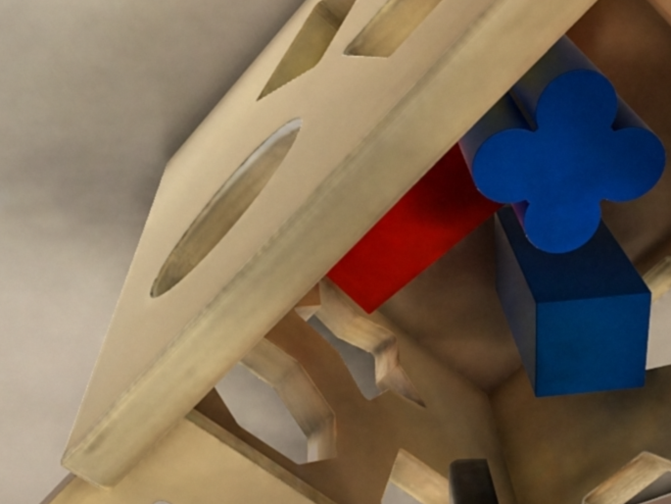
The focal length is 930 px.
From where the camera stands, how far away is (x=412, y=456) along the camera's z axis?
0.242m

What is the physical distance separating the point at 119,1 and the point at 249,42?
0.038 metres

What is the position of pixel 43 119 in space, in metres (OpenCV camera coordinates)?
(-0.087, -0.039, 0.283)

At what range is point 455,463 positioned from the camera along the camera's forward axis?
15.8cm

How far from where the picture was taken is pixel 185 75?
0.278 meters

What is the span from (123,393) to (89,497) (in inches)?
1.41

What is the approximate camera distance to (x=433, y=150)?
0.451ft

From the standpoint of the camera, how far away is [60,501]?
0.182 m

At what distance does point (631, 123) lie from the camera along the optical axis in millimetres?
203

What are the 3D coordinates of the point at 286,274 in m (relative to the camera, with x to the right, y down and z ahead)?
(-0.008, 0.004, 0.146)

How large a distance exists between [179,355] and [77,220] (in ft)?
0.519

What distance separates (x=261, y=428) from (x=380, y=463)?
11.8 cm

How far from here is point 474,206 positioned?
0.251m

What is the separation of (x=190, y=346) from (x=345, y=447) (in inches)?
3.09

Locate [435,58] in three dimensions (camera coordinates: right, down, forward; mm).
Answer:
(14, -28, 134)

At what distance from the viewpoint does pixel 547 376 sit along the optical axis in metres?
0.241

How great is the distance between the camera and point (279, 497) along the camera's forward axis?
0.600ft
